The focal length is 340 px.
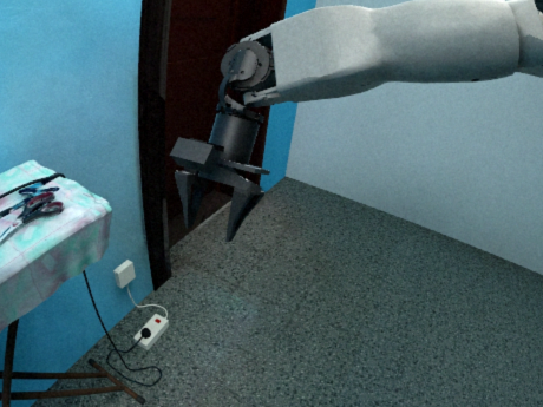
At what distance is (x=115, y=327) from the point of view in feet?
4.205

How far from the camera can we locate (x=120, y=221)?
46.05 inches

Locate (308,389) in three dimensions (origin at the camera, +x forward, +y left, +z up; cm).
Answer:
(116.0, -13.5, -71.2)

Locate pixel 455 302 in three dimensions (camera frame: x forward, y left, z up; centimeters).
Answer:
(164.8, -102.2, -54.6)

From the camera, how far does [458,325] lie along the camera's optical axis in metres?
1.504

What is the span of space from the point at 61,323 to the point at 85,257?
65.7 cm

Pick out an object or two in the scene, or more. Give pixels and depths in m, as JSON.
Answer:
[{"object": "scissors", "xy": [25, 215], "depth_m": 0.512}]

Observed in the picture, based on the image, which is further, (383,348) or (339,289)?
(339,289)

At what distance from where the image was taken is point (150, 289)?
1.477 meters

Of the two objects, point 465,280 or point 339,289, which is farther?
point 465,280

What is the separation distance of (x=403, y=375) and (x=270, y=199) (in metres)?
1.440

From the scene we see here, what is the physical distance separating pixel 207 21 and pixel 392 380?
193.3 centimetres

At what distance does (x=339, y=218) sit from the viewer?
2.237 metres

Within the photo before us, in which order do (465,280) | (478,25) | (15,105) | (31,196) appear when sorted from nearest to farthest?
(478,25), (31,196), (15,105), (465,280)

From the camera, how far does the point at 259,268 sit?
1730 mm

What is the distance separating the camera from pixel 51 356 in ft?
3.174

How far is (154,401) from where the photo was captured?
1.032 meters

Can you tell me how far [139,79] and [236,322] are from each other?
104.2 cm
